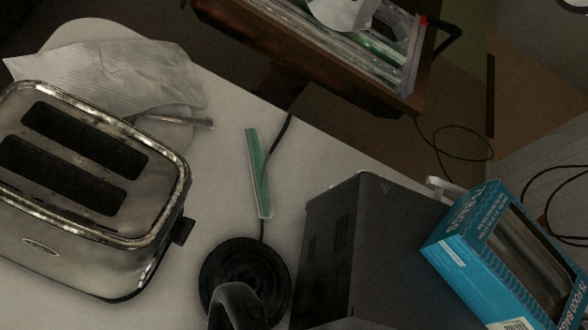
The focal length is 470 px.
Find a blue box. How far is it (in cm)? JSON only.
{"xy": [528, 283], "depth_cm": 62.1}
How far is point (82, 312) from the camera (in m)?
0.604
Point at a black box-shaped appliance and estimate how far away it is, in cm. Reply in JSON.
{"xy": [415, 314], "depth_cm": 58.0}
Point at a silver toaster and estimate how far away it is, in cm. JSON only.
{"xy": [60, 210], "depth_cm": 47.1}
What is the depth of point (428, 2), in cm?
131.7
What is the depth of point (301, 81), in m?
1.173
